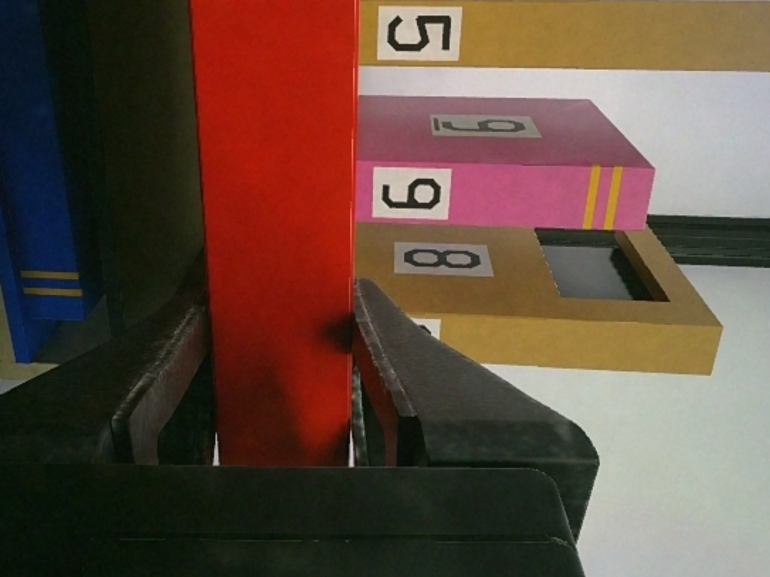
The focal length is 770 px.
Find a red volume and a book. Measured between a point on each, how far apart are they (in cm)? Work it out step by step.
Red volume: pixel (258, 261), depth ≈ 13.2 cm
Book: pixel (518, 146), depth ≈ 31.3 cm
Difference in the image plane ≈ 10.5 cm
Depth difference = 31.3 − 13.2 = 18.1 cm
Straight-line distance = √(difference in the image plane² + depth difference²) = √(10.5² + 18.1²) = 20.9 cm
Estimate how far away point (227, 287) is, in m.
0.134
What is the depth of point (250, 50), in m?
0.117
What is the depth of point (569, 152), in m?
0.306
